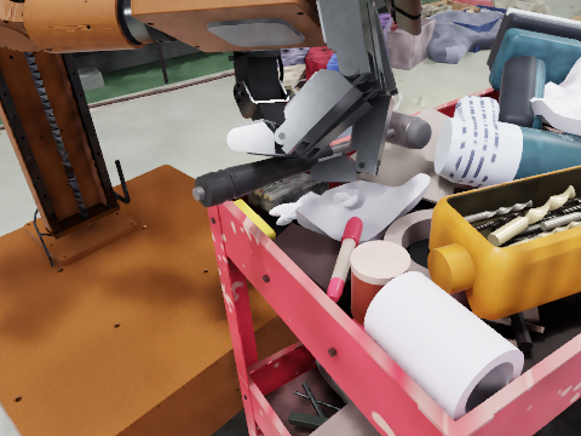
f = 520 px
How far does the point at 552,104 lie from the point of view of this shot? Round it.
Depth: 50 centimeters.
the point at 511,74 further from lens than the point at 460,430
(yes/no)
Yes.
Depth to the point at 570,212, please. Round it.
It's about 40 centimeters away.
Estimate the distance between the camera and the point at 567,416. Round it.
About 57 centimeters.
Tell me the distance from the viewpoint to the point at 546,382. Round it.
Roughly 32 centimeters from the viewpoint.
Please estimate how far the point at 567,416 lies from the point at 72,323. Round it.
Around 76 centimeters.
